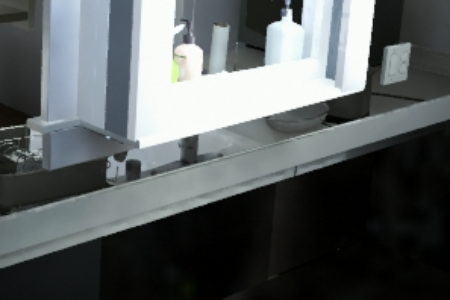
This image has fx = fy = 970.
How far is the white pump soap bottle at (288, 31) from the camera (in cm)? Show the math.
Physical size ≈ 9.6 cm
Endpoints: (267, 31), (304, 31)
Size in pixels = 304 - 267 = 37 px
Depth = focal length × physical size / size in pixels = 970 × 9.6 / 37 = 251.7 cm
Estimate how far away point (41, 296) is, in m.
2.21
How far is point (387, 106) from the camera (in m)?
3.26
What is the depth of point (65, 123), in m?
2.08
